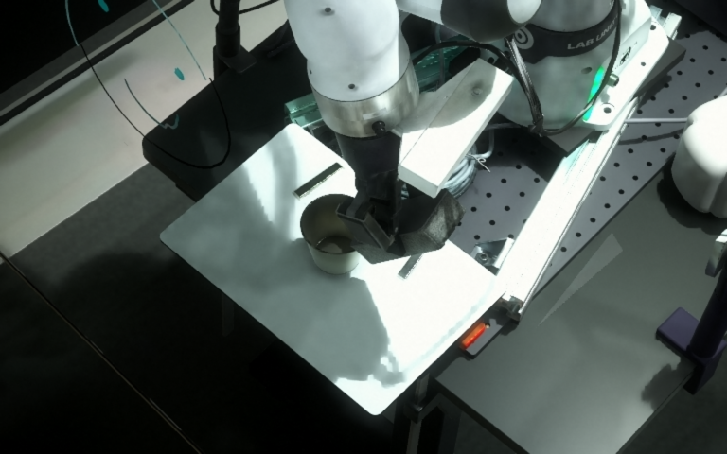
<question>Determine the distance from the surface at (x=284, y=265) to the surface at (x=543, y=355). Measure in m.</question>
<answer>0.28 metres</answer>
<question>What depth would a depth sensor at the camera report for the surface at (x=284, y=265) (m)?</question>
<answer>1.82 metres</answer>
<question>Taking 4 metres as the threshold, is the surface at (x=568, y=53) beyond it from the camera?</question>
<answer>No</answer>
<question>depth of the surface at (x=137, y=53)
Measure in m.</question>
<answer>3.01 metres</answer>
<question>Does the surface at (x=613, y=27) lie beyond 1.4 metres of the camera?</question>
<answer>Yes</answer>
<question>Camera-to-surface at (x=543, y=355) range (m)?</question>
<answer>1.84 metres</answer>
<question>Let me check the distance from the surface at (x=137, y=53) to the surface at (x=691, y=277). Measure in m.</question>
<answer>1.37 metres</answer>
